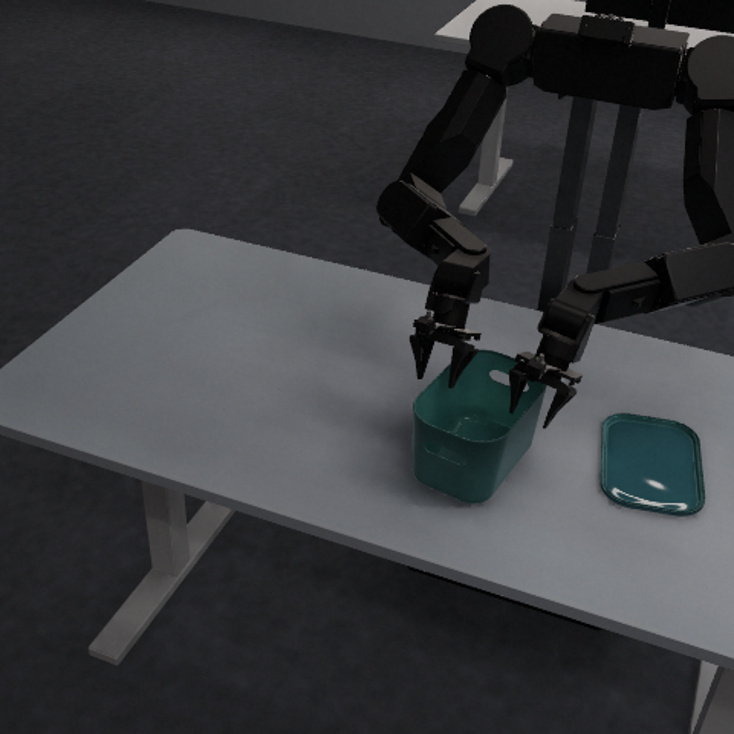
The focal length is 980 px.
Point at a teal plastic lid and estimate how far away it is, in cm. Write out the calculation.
Location: (669, 483)
Edge pixels: (601, 463), (701, 466)
Apparent span = √((701 − 601)² + (466 − 463)²) = 100 px
Actual span ≈ 17.8 cm
Distance from the camera = focal length × actual span ÷ apparent span = 980 × 17.8 ÷ 100 = 174.4 cm
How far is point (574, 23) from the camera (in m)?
1.831
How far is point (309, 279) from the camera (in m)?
2.221
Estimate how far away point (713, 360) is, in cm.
201.9
